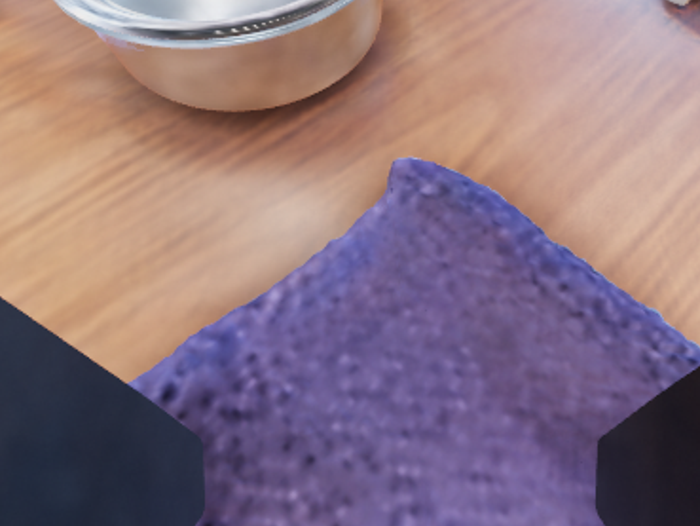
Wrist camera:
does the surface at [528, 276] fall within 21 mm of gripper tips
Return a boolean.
false
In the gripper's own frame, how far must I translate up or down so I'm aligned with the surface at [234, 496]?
1.1 cm down
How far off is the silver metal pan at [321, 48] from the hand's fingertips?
10.7 cm
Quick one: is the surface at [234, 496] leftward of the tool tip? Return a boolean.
true
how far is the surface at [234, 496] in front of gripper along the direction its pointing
1.1 cm
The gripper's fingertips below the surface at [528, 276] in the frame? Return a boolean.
true
